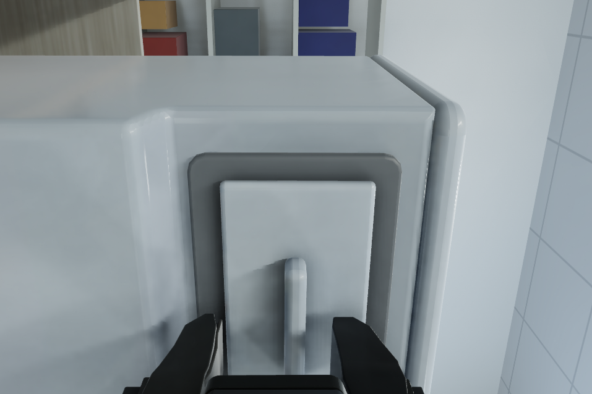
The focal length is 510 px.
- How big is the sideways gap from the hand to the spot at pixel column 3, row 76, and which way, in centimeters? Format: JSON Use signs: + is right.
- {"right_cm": -11.6}
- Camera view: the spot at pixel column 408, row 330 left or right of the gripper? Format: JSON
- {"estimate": "right"}
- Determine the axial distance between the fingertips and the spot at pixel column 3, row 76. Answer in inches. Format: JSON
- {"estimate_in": 2.8}
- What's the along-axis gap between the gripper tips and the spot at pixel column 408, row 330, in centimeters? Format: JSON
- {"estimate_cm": 1.3}
